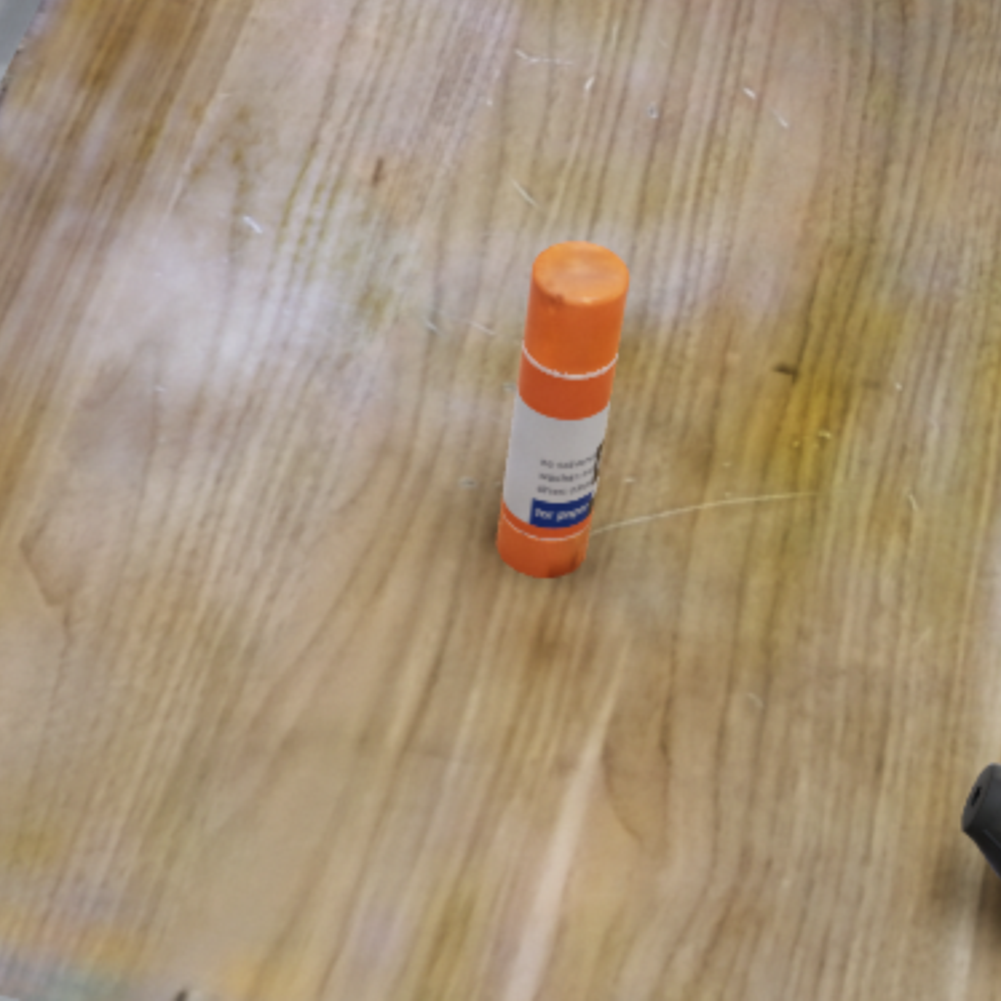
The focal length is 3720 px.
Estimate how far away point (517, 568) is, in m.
1.059
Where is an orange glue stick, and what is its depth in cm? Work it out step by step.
Pixel: (555, 483)
Edge pixels: (508, 454), (599, 467)
Apparent size = √((599 − 508)² + (467 − 454)²) = 92 px
Real size ≈ 2.5 cm
Depth = focal length × real size ÷ apparent size = 3720 × 2.5 ÷ 92 = 101.1 cm
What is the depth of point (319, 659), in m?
1.031
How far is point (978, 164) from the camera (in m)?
1.213
